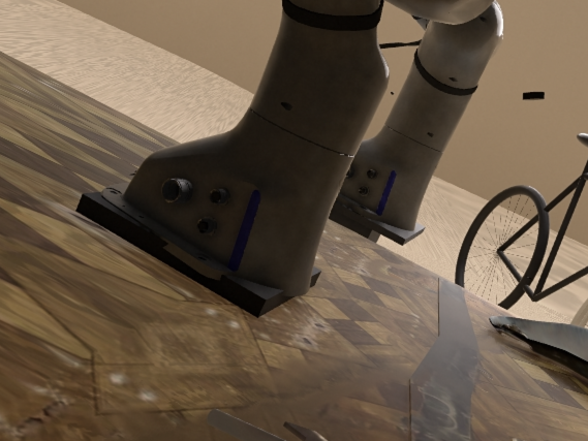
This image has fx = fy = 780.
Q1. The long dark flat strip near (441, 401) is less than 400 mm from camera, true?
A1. no

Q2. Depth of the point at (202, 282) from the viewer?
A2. approximately 687 mm

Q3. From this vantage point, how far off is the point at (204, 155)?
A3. approximately 713 mm

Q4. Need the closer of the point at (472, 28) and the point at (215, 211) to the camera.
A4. the point at (215, 211)

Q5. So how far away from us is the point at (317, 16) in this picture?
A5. approximately 653 mm

